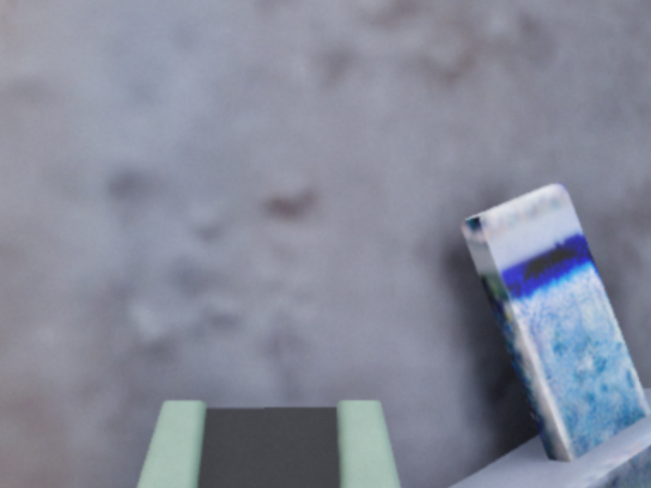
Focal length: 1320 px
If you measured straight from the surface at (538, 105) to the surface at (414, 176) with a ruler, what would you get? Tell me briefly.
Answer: Just about 24 mm.
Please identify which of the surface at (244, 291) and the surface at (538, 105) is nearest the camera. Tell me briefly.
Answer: The surface at (244, 291), I think.
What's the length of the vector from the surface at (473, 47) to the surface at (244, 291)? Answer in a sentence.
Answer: I get 48 mm.
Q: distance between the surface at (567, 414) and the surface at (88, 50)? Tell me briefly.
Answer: About 75 mm apart.
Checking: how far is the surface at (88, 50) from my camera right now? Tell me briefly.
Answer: Around 147 mm.
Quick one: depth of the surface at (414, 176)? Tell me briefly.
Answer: Roughly 173 mm from the viewpoint.
